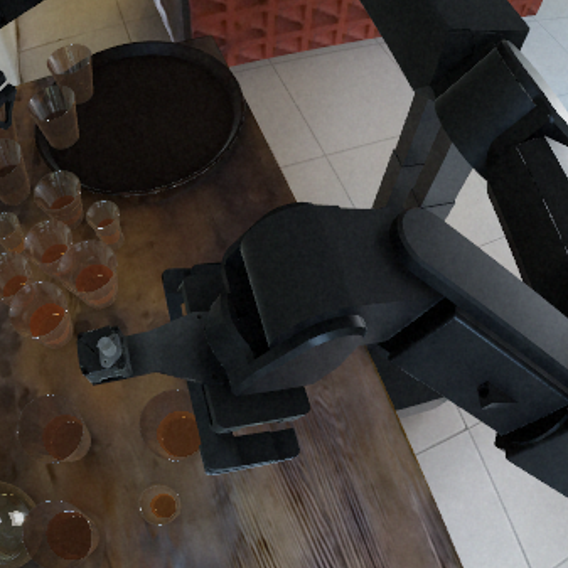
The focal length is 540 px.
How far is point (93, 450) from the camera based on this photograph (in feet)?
1.960

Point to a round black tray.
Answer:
(171, 133)

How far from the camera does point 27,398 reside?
615 millimetres

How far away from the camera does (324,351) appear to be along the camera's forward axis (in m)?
0.261

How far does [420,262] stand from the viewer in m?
0.262

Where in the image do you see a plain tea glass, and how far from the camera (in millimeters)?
(44, 442), 569 millimeters

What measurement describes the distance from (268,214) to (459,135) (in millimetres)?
303

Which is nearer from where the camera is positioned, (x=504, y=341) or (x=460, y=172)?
(x=504, y=341)

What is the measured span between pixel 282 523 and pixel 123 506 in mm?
184

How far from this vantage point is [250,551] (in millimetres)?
565

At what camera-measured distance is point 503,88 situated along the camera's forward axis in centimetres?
45.3

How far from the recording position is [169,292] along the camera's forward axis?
1.190ft

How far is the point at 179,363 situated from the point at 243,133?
593 millimetres

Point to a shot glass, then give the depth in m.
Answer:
(159, 503), 0.549 m

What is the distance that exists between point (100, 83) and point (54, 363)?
505 mm

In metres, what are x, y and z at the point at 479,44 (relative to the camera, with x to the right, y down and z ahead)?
(0.212, -0.245, 0.500)

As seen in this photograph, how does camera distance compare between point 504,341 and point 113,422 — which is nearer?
point 504,341

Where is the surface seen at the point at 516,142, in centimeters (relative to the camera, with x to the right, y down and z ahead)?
(21.6, -12.4, 44.9)

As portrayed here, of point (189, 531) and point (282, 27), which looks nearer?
point (189, 531)

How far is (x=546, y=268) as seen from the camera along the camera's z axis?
1.309 ft
